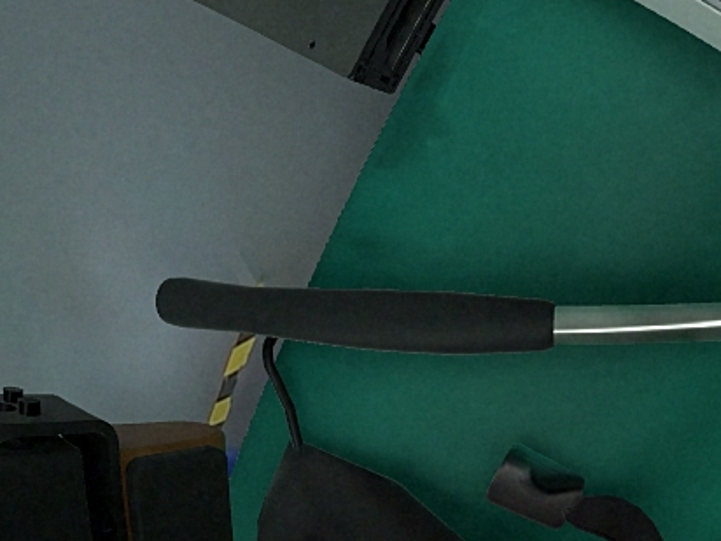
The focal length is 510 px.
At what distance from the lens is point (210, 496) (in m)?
0.09

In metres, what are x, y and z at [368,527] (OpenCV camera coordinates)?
(-0.001, 0.096, 0.175)

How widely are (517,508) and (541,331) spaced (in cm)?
7.4

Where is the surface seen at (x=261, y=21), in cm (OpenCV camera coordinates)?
(-12.5, -27.9, 53.7)

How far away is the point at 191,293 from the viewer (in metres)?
0.19

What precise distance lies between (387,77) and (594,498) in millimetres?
541

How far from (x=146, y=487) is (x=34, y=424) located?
21 mm

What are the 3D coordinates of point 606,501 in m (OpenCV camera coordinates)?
(0.080, 0.083, 0.151)

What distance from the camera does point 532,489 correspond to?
6.27 inches

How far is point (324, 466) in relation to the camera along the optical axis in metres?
0.19

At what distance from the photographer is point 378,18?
0.48 meters

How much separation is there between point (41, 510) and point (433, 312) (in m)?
0.11

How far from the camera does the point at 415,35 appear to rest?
1.904ft

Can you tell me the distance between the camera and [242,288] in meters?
0.18

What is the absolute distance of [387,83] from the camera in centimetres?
59.3

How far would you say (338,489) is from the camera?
0.605 ft
